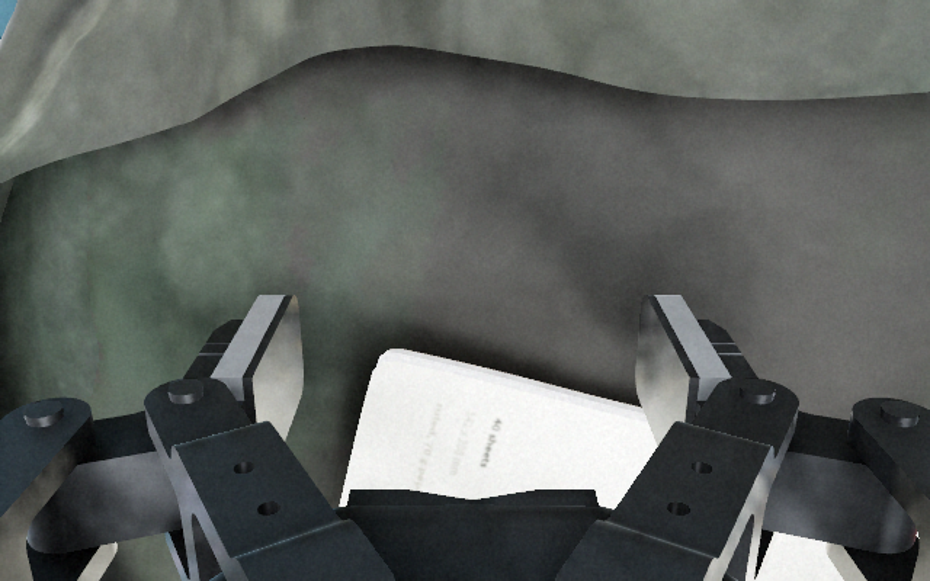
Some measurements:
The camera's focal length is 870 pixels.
<question>How much should the claw move across and up or down to aim at the spot at pixel (85, 388)?</question>
<answer>9 cm left, then 2 cm down</answer>
<question>How much should the claw move across and up or down to aim at the spot at pixel (744, 183)?</question>
<answer>5 cm right, then 3 cm up</answer>
<question>How much should the claw move across and up or down to aim at the spot at pixel (361, 140)?</question>
<answer>2 cm left, then 4 cm up</answer>
<question>How far off is the spot at pixel (85, 388) from whoever took this picture?</question>
<answer>21 cm</answer>
